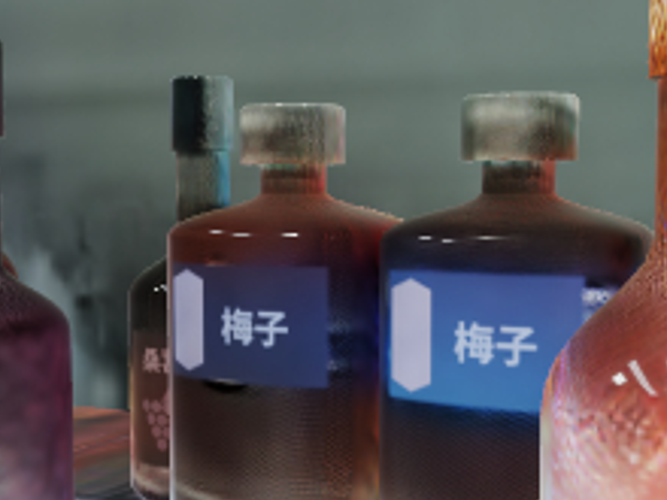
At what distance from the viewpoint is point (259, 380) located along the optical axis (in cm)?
39.1

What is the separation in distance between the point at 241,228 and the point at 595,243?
119 mm

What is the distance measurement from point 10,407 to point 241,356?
79 mm

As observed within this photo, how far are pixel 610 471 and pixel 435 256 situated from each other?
14.0 centimetres

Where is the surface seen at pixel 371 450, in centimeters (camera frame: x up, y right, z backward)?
(-6.8, 1.3, -39.5)

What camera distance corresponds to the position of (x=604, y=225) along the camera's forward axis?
351 mm

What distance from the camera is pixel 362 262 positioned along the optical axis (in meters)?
0.388

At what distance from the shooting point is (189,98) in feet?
1.659

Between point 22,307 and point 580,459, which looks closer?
point 580,459

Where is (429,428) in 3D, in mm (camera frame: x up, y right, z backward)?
(-55, 29, -361)

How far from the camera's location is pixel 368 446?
1.291 ft

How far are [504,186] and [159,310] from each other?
0.182 meters

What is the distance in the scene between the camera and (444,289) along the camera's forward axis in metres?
0.356

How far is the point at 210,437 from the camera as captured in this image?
40.2cm

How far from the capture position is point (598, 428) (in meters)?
0.228

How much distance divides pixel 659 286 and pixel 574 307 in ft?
0.345

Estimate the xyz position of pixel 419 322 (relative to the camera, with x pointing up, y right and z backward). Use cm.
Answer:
(-2.2, 2.7, -36.1)

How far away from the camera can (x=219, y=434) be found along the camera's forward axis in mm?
400

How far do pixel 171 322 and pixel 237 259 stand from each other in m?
0.042
